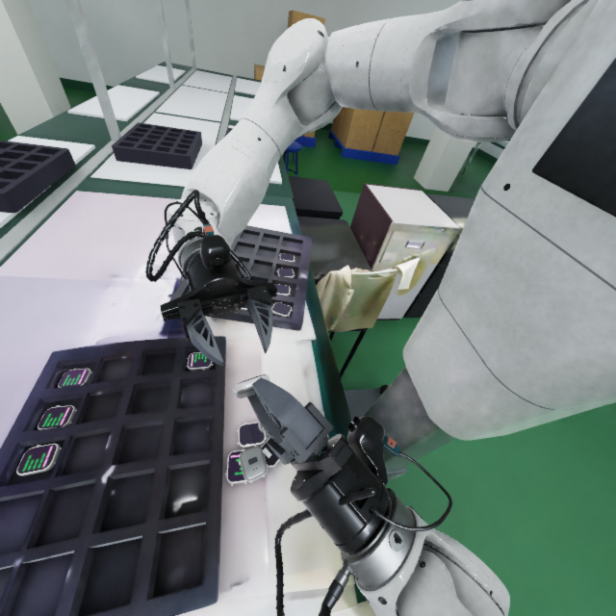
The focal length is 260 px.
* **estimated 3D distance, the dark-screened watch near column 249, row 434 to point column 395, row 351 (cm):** 134.8
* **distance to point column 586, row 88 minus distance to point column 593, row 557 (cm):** -89.6
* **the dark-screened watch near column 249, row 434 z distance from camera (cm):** 44.0
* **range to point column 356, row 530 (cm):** 22.0
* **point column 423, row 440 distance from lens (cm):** 39.2
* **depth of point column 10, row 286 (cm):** 59.9
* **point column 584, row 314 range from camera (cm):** 16.5
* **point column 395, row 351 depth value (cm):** 162.2
